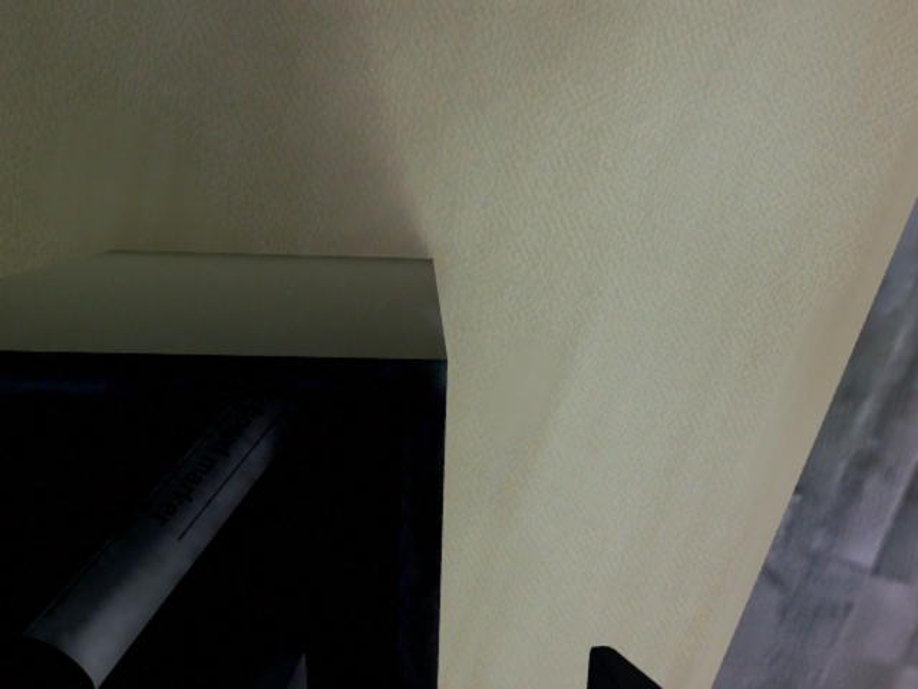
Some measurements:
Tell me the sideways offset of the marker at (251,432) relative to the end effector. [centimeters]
4cm to the left.
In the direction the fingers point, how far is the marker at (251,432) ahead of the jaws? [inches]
3in more.
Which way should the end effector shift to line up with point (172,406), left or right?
Left, no doubt.
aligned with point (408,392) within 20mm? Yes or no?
no
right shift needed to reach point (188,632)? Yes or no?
no
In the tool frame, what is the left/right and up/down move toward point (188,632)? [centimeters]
You'd move 6cm to the left and 4cm down.
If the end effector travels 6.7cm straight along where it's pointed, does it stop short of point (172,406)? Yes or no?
yes
